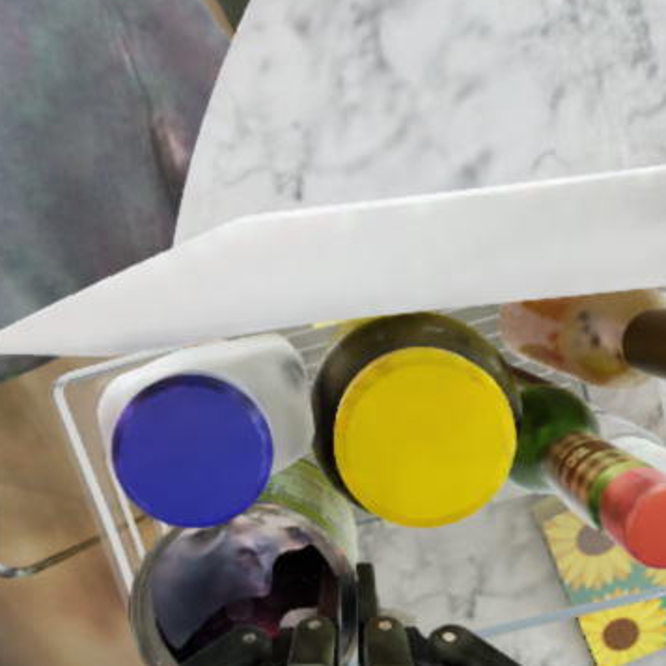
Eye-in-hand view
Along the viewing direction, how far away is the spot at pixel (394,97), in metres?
0.301 m.
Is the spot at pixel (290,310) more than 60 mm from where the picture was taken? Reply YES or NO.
YES.
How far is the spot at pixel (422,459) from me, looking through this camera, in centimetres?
14.8 cm.
